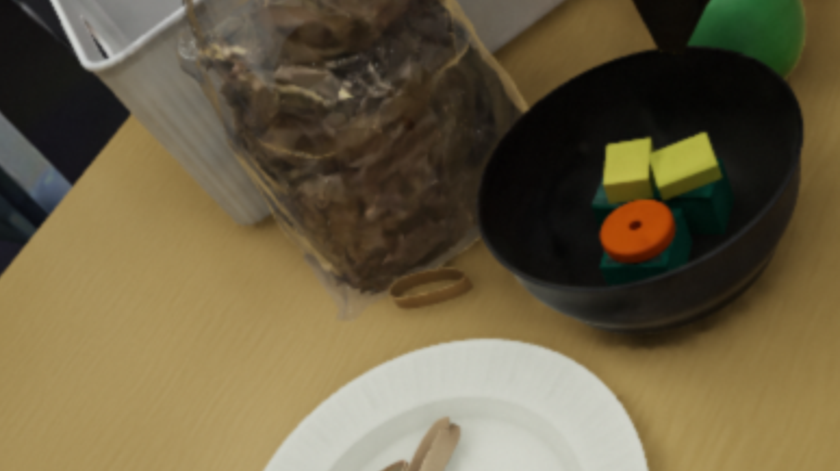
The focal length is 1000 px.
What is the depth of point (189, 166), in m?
0.682
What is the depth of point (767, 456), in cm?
46.2
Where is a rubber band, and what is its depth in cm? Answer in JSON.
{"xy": [413, 302], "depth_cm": 60.9}
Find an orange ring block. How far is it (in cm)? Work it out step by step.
Position in the image: (641, 239)
Edges: (601, 244), (674, 219)
Apparent span = sqrt((674 - 601)^2 + (244 - 219)^2) = 77 px
Actual span: about 3.9 cm
Depth = focal length * actual span / apparent span = 1000 * 3.9 / 77 = 50.6 cm
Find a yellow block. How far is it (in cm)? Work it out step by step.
Position in the image: (667, 166)
Edges: (655, 177), (713, 155)
Apparent span = sqrt((713 - 655)^2 + (177 - 155)^2) = 62 px
Actual span: about 3.1 cm
Depth = focal length * actual span / apparent span = 1000 * 3.1 / 62 = 50.0 cm
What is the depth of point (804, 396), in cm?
47.2
